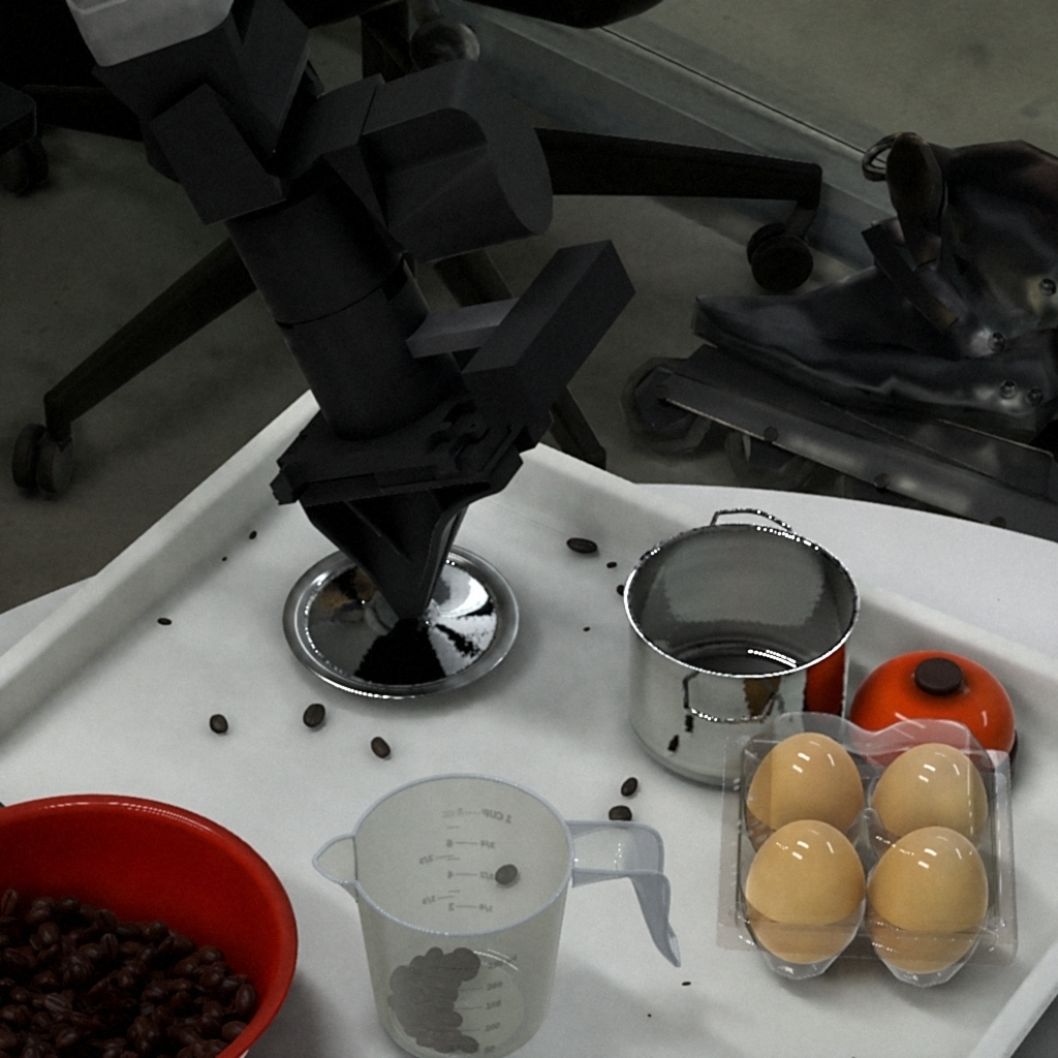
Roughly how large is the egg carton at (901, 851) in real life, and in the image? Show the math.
Actual size ≈ 11.2 cm
Edge pixels: (720, 842), (1014, 857)
Apparent size = √((1014 − 720)² + (857 − 842)²) = 294 px
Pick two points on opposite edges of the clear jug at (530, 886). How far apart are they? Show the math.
Actual size ≈ 11.6 cm
Edge pixels: (366, 958), (657, 832)
Apparent size = √((657 − 366)² + (958 − 832)²) = 317 px
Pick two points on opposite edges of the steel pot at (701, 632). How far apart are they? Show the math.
Actual size ≈ 10.4 cm
Edge pixels: (626, 699), (850, 575)
Apparent size = √((850 − 626)² + (699 − 575)²) = 256 px
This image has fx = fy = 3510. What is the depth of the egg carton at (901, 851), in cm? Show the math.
Distance = focal length × actual size / apparent size = 3510 × 11.2 / 294 = 133.7 cm
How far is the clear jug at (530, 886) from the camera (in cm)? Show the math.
Distance = focal length × actual size / apparent size = 3510 × 11.6 / 317 = 128.4 cm
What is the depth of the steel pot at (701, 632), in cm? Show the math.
Distance = focal length × actual size / apparent size = 3510 × 10.4 / 256 = 142.6 cm
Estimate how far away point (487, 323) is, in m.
1.352
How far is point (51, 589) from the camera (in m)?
2.617
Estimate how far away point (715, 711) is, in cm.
139.3
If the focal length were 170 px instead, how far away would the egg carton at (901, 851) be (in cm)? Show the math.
Distance = focal length × actual size / apparent size = 170 × 11.2 / 294 = 6.5 cm
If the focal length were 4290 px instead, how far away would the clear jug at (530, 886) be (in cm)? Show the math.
Distance = focal length × actual size / apparent size = 4290 × 11.6 / 317 = 157.0 cm
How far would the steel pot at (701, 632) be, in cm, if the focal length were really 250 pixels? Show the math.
Distance = focal length × actual size / apparent size = 250 × 10.4 / 256 = 10.2 cm
